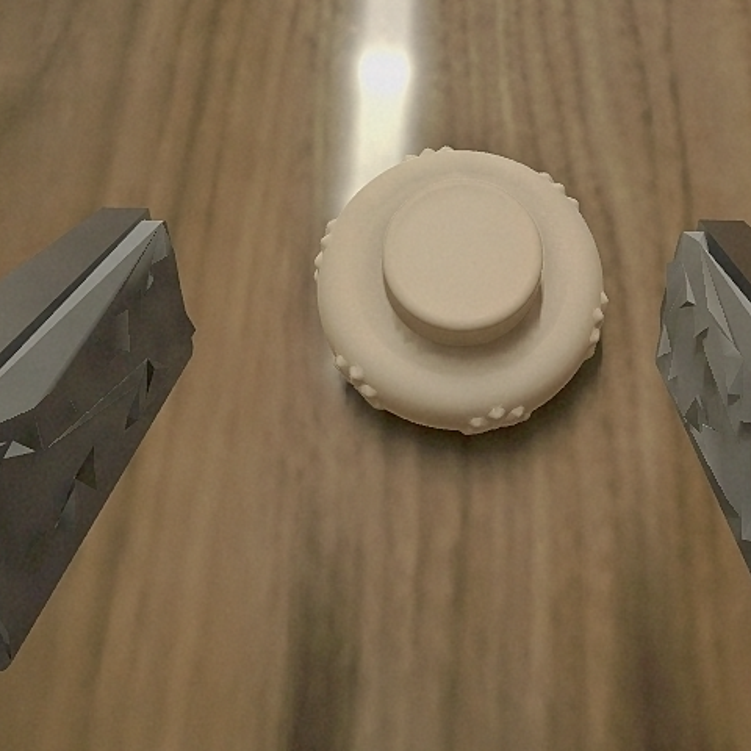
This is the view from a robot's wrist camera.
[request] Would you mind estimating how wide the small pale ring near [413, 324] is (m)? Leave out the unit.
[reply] 0.051
